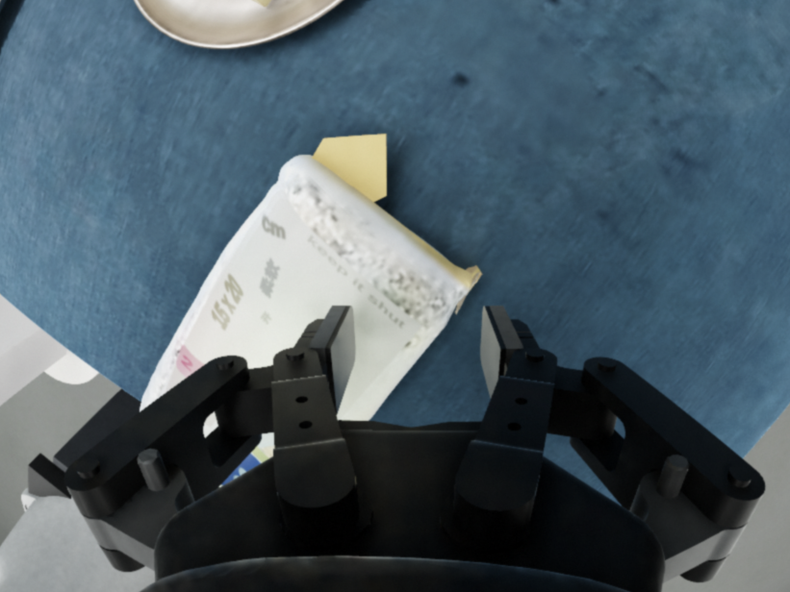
The along-axis distance from the fingertips to the spot at pixel (64, 52) works out to 69 mm.
Horizontally, the spot at pixel (64, 52) is offset from the gripper to the left.
To line the gripper up with the spot at pixel (64, 52) in its own frame, it must move 139 mm up.
